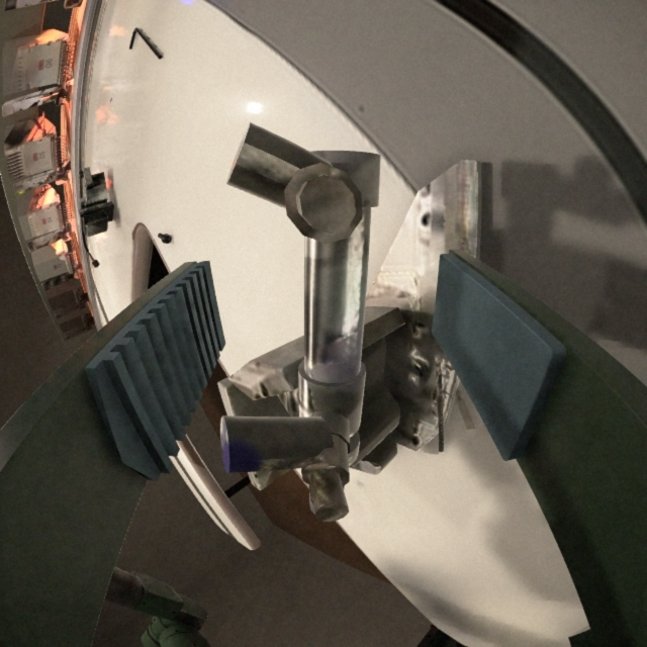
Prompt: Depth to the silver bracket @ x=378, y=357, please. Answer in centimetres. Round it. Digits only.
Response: 11

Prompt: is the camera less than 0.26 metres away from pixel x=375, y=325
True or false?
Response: true

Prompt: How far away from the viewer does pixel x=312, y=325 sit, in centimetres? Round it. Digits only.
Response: 7

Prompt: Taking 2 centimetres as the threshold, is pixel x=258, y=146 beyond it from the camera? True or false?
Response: true

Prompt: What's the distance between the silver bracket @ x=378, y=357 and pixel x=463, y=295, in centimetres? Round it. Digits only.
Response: 6

